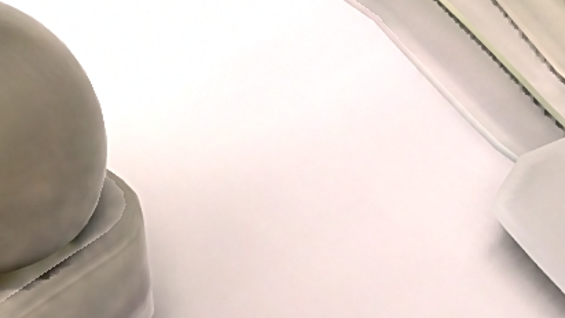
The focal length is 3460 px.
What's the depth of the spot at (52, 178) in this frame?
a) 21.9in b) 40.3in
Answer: b
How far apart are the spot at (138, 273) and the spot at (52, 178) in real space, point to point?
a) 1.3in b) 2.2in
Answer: b
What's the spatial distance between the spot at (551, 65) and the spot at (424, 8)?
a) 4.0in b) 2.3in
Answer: b
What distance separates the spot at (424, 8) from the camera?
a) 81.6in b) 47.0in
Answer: b
